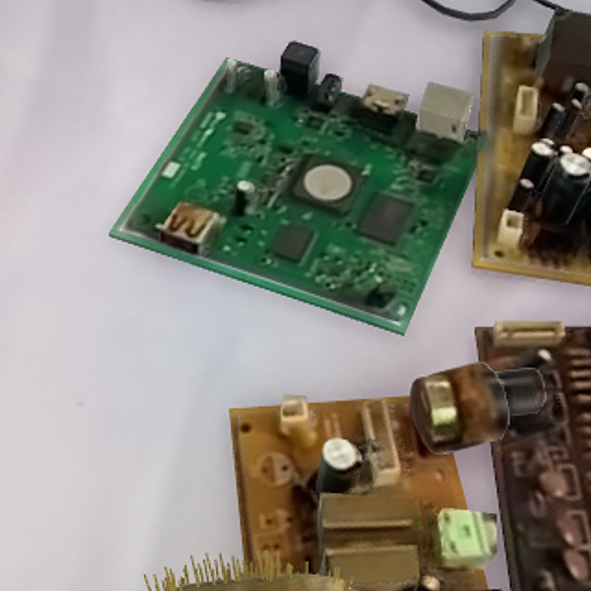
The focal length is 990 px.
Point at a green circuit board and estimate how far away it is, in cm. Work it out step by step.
Location: (361, 204)
Edge pixels: (179, 127), (454, 219)
Size in the image = √((454 − 179)² + (219 − 127)²) = 290 px
Physical size ≈ 10.0 cm
Distance = focal length × physical size ÷ size in the image = 990 × 10.0 ÷ 290 = 34.1 cm
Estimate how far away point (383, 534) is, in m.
0.245
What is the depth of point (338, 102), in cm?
35.2
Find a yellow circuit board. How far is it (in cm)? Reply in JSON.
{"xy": [538, 148], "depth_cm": 31.1}
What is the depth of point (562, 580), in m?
0.253
